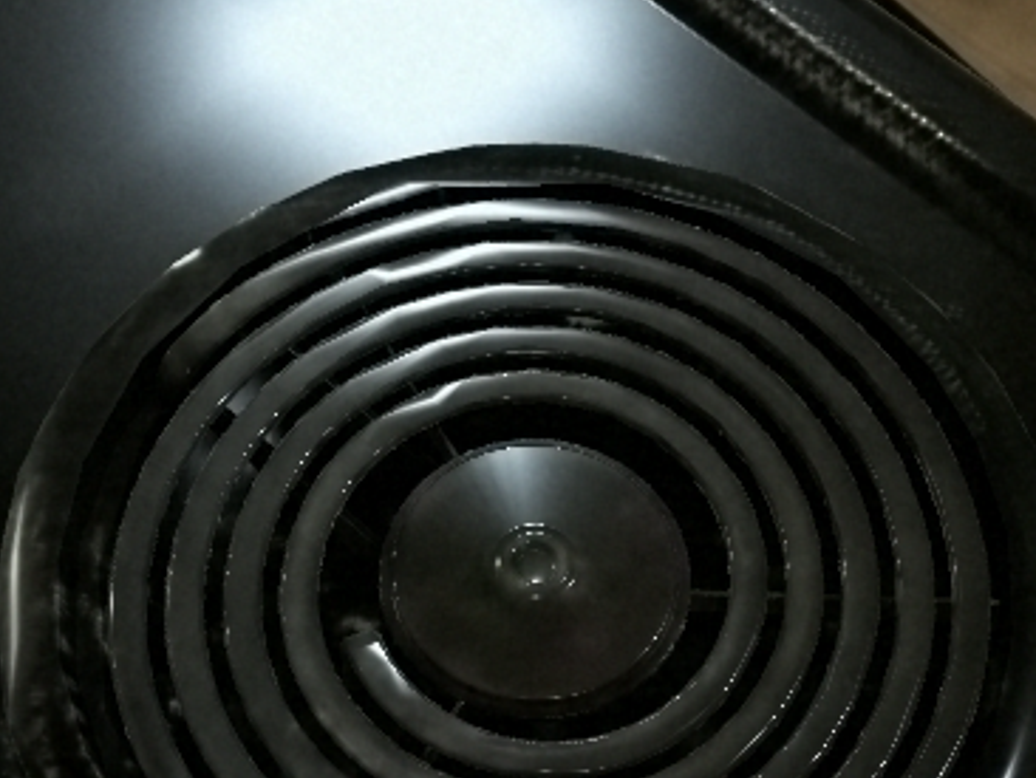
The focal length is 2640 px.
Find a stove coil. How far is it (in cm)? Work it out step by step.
Location: (488, 592)
Endpoints: (107, 599), (990, 599)
Size in pixels = 990 − 107 = 883 px
True size ≈ 18.4 cm
Distance = focal length × true size / size in pixels = 2640 × 18.4 / 883 = 55.0 cm
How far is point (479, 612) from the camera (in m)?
0.549
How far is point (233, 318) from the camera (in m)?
0.580
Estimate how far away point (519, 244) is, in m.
0.594
